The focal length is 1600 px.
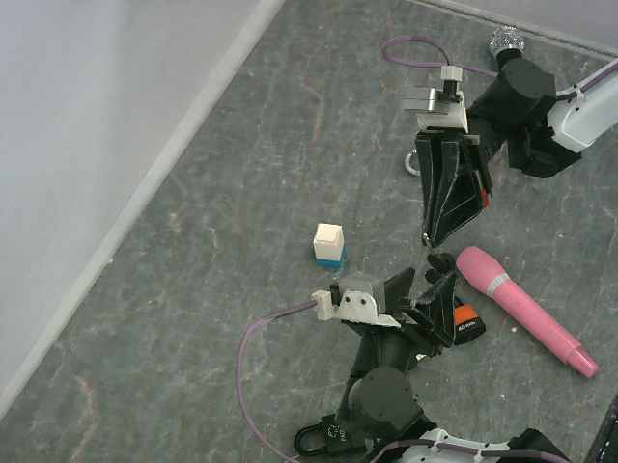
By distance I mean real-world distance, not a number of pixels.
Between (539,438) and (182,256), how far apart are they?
820mm

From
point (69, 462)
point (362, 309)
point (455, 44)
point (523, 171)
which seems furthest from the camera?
point (455, 44)

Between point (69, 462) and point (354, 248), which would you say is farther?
point (354, 248)

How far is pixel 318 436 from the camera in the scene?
2.02 metres

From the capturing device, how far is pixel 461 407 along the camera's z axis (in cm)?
202.0

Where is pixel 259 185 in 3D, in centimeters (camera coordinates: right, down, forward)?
(-7.0, -6.4, 225.3)

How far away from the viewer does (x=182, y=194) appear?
226.0 cm

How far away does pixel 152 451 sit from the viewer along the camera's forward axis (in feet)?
6.68

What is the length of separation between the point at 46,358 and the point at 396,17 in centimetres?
73.5

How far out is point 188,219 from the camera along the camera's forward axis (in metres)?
2.23

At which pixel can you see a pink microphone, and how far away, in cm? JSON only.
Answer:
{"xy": [482, 273], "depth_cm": 207.9}

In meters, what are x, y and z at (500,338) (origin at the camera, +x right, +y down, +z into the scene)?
(0.248, 0.138, 2.070)

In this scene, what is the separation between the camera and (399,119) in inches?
90.18

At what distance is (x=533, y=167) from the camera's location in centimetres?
188.4

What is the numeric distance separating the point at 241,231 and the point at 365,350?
539mm

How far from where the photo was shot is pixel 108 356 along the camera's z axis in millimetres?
2124

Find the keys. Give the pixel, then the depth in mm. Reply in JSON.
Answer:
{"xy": [445, 258], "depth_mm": 1817}

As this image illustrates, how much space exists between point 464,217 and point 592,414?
0.34 m

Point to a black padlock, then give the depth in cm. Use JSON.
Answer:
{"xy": [338, 449], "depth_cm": 198.3}
